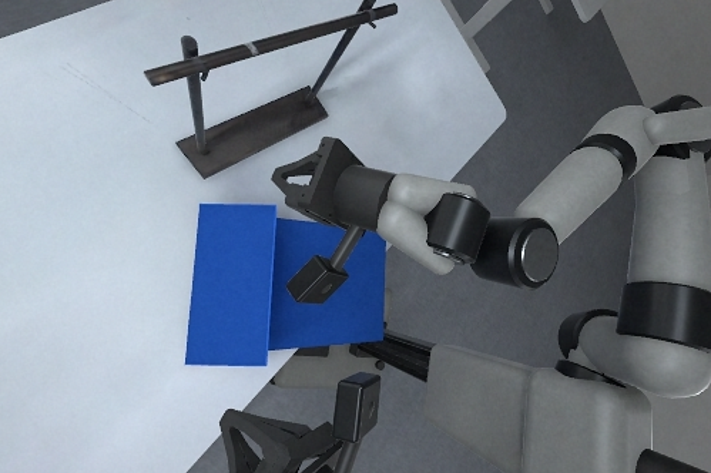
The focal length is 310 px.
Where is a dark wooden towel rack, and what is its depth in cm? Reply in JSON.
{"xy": [289, 114], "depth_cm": 75.3}
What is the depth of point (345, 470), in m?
0.238
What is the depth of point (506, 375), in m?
0.532
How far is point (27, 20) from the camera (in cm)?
109.3
